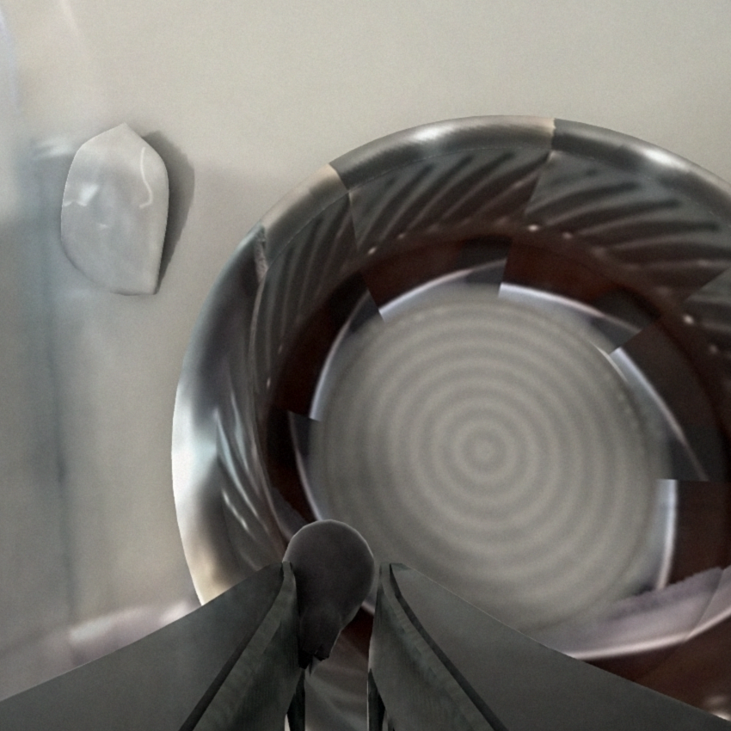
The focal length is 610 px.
[request] Tell me which of the spot at (x=60, y=394) and the spot at (x=715, y=67) is more distant from the lens. Tell me briefly.
[reply] It would be the spot at (x=715, y=67).
[request] Find the distance between the spot at (x=242, y=700) and the camera. Tell me briefly.
[reply] Somewhere near 3.5cm.
[request] Going by depth from the camera, is the spot at (x=403, y=146) the nearer one relative to the spot at (x=8, y=193)?
[reply] Yes
